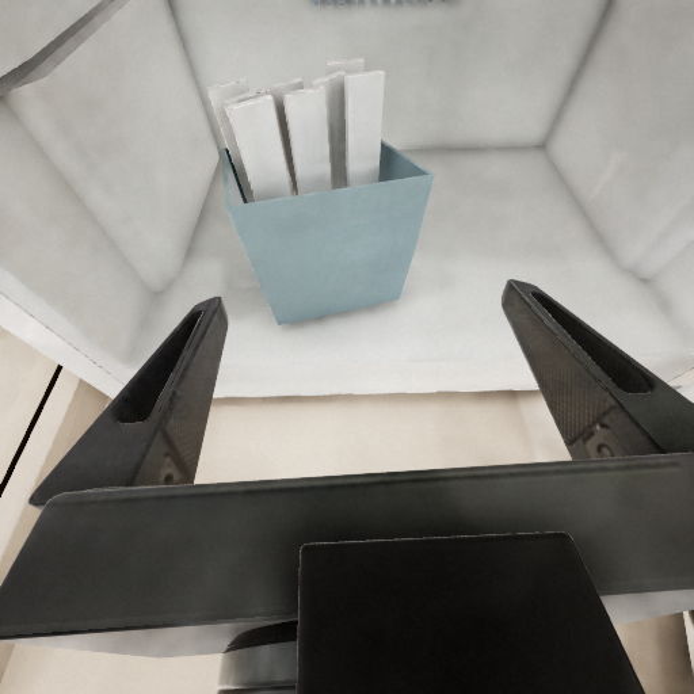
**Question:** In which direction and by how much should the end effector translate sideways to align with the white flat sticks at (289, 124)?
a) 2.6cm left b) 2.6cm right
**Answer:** a

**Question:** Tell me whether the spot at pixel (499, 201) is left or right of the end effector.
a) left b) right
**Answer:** b

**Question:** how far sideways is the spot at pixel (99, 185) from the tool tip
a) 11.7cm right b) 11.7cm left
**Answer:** b

